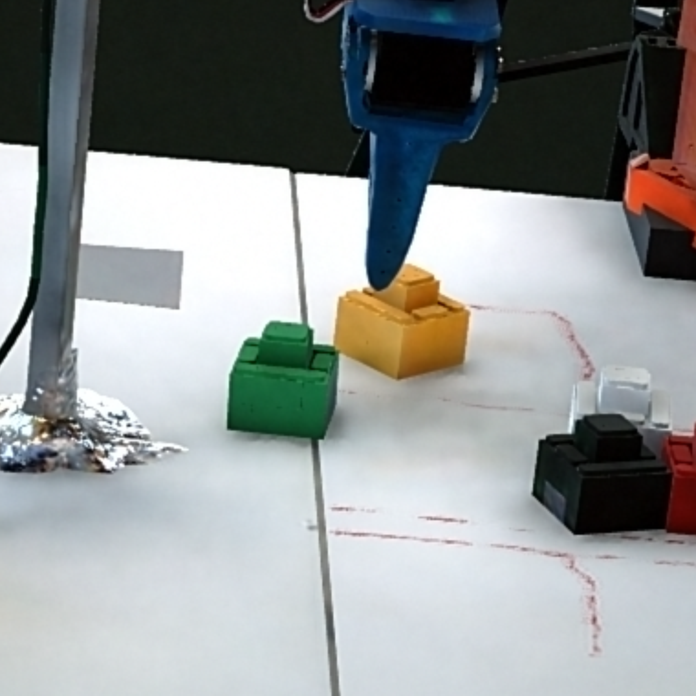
Query: In this picture, how far from the camera is the black block seen at (601, 497) in feet?
Result: roughly 4.7ft
Query: Estimate how far from the lens the green block seen at (292, 402) is. Report lengths in feet.
Result: roughly 4.9ft
Query: how wide is the black block seen at (601, 497), more than 0.3ft? Answer yes or no.
Result: no
Query: At what distance from the camera does the yellow-orange block seen at (389, 336) appear in feet?
Result: roughly 5.1ft
